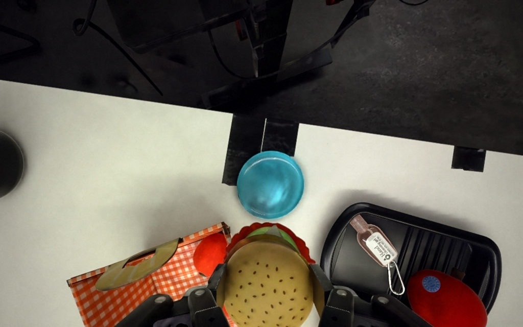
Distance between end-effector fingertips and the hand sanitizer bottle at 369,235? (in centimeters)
~21 centimeters

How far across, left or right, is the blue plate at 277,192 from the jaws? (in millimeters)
right 19 millimeters

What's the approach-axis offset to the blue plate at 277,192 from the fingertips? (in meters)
~0.16 meters

